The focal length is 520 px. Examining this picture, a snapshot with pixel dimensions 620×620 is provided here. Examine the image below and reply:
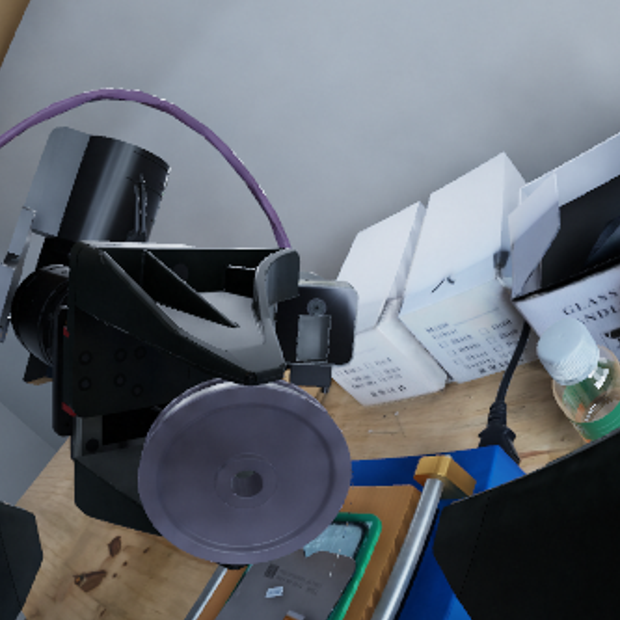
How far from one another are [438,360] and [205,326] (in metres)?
0.34

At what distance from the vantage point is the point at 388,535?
248mm

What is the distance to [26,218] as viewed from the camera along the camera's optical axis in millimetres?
224

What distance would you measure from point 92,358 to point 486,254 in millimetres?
309

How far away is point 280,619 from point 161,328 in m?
0.19

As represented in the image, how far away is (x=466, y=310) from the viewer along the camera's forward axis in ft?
1.28

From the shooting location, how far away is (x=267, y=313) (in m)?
0.15

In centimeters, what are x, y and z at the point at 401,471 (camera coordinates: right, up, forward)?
(5.8, -10.2, 31.2)

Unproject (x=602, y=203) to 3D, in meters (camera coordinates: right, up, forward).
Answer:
(0.232, 0.066, 0.360)

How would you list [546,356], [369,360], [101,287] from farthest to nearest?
1. [369,360]
2. [546,356]
3. [101,287]

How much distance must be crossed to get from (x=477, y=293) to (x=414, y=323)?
0.209 feet

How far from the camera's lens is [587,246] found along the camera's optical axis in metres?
0.35

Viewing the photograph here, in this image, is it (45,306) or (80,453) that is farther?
(45,306)

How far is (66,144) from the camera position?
0.776 feet

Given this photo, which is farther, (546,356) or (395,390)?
(395,390)

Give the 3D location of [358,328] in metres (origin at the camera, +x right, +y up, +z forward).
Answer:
(0.042, -0.017, 0.448)

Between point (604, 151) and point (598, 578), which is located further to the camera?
point (604, 151)

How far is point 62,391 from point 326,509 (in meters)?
0.11

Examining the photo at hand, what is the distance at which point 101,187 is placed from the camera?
23.9 centimetres

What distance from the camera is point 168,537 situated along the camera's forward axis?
11.3 centimetres

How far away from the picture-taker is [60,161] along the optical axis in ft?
0.77

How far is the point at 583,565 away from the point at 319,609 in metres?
0.21

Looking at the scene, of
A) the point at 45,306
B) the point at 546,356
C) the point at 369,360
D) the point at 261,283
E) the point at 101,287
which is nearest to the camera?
the point at 101,287
